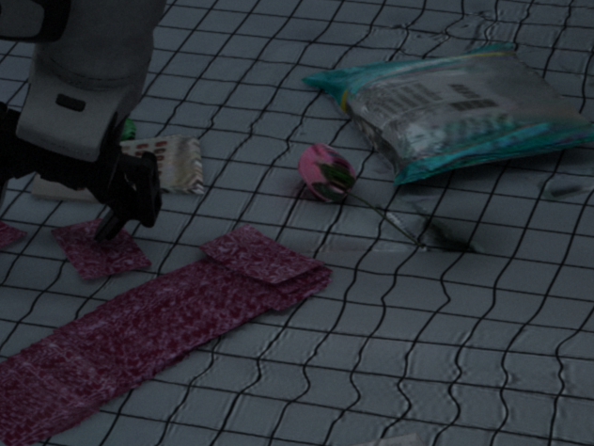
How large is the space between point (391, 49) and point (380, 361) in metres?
0.529

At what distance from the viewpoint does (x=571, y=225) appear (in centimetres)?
194.9

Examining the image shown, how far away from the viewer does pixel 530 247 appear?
191.9 cm

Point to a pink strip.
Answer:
[42, 403]

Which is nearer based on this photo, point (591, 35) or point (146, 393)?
point (146, 393)

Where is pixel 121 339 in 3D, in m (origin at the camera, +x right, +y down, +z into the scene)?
(-0.133, 0.088, 1.808)

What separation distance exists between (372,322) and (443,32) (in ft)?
1.679

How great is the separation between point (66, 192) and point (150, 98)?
187 millimetres

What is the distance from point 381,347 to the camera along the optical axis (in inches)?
70.61

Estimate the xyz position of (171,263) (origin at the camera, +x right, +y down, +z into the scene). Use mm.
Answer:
(-100, 33, 1910)

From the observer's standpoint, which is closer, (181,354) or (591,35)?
(181,354)

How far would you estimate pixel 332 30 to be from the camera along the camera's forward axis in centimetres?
227.1

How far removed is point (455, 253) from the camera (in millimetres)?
1914

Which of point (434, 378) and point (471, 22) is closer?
point (434, 378)

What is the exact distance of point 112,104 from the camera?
69.97 inches

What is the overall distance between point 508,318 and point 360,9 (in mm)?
567

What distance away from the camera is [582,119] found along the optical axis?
2.051 meters

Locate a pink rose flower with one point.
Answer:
(327, 184)

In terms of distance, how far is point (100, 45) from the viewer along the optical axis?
5.749ft
